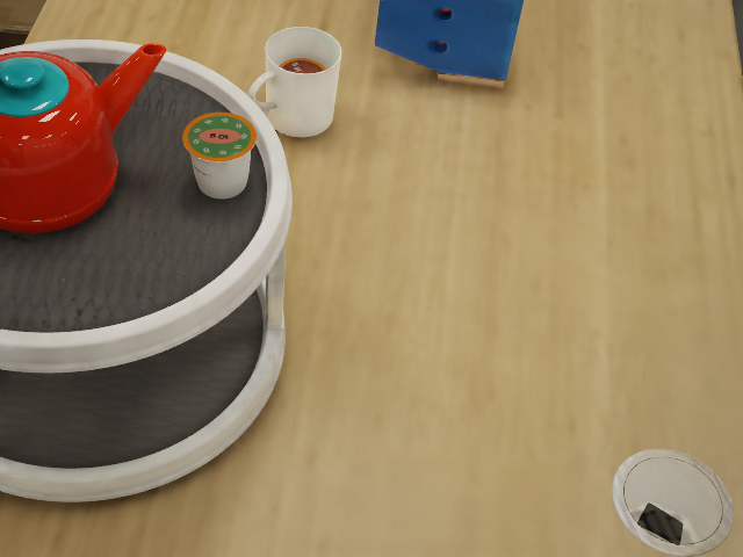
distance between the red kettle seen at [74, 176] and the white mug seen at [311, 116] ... 384 millimetres
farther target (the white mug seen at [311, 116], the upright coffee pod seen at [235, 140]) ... the white mug
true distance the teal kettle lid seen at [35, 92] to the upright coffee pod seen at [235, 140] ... 134 millimetres
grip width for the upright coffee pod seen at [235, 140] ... 46 millimetres
